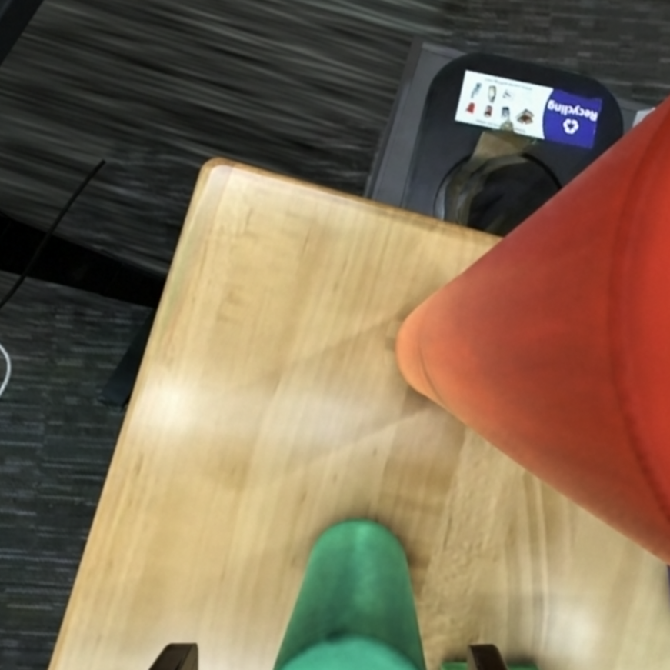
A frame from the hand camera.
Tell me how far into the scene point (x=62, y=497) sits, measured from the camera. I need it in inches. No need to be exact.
I'd estimate 46 inches.
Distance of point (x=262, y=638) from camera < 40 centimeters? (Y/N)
Y
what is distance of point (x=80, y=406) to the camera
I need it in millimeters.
Depth: 1178 millimeters.
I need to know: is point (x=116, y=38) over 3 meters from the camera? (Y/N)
N
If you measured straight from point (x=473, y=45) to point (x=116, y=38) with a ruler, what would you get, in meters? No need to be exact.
~0.93 meters
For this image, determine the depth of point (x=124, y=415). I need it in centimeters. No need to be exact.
117 centimeters or so.
